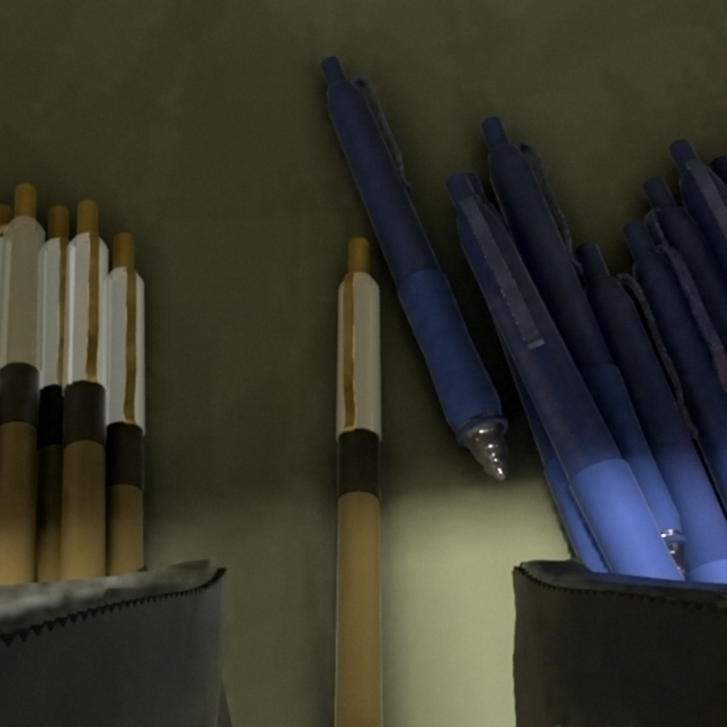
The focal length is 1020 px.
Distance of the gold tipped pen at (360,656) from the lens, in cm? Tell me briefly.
In camera coordinates, the gold tipped pen at (360,656) has a depth of 19.6 cm.
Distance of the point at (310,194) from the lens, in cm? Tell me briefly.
In camera coordinates, the point at (310,194) has a depth of 27.5 cm.
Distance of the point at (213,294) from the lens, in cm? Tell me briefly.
In camera coordinates, the point at (213,294) has a depth of 25.4 cm.
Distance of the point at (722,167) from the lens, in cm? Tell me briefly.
In camera coordinates, the point at (722,167) has a depth of 27.7 cm.
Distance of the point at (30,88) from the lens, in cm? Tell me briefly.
In camera coordinates, the point at (30,88) has a depth of 29.5 cm.
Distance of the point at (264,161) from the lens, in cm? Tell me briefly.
In camera coordinates, the point at (264,161) has a depth of 28.2 cm.
